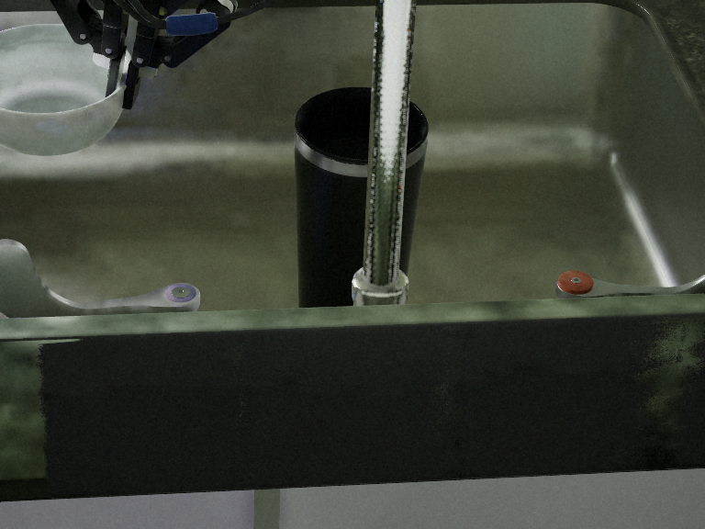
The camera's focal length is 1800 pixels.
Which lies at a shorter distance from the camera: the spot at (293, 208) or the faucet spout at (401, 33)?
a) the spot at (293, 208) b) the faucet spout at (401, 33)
b) the faucet spout at (401, 33)
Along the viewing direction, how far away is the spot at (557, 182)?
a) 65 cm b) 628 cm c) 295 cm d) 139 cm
d) 139 cm
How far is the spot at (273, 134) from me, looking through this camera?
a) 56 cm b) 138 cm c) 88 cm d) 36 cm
b) 138 cm
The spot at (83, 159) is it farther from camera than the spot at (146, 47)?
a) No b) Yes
b) Yes
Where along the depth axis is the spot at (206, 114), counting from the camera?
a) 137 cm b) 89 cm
a) 137 cm
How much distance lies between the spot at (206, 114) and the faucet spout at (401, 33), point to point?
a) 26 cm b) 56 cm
b) 56 cm
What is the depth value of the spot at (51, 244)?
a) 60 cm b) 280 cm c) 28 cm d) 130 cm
d) 130 cm
